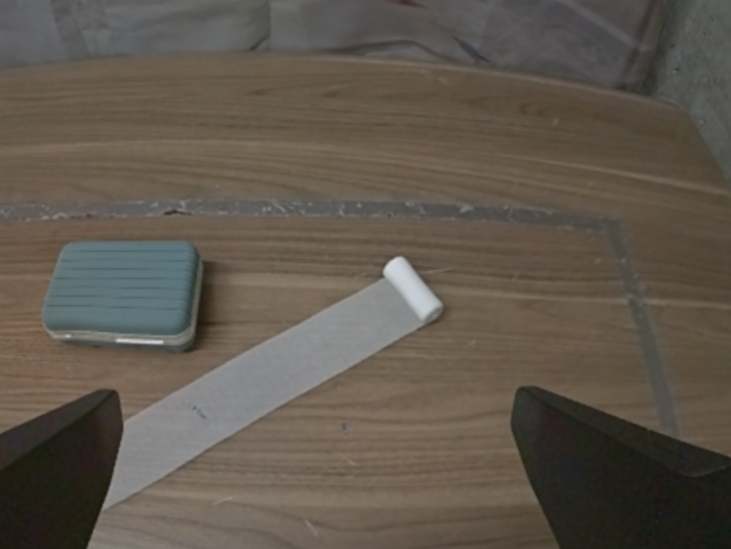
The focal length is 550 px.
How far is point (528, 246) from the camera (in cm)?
47.1
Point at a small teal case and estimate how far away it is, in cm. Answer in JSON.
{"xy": [145, 312], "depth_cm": 38.1}
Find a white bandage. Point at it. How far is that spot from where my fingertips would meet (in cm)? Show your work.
Where the fingertips would meet: pixel (320, 415), depth ≈ 11.6 cm
White bandage: pixel (172, 440), depth ≈ 37.4 cm
Forward = object depth - fingertip depth = 37.4 - 11.6 = 25.8 cm
Right of the fingertips ≈ -9.5 cm
Down from the fingertips ≈ 6.7 cm
Distance = √(forward² + right² + down²) = √(25.8² + (-9.5)² + 6.7²) = 28.3 cm
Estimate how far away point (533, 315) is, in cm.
43.3
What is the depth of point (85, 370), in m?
0.404
